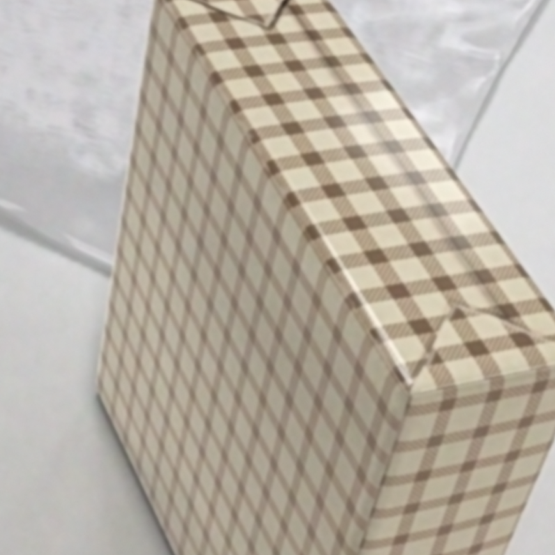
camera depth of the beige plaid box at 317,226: 28.3 centimeters.
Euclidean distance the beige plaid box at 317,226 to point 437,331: 2.6 centimeters.
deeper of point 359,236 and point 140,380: Point 140,380.
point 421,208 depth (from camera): 29.0 centimeters.
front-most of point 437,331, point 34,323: Point 437,331.
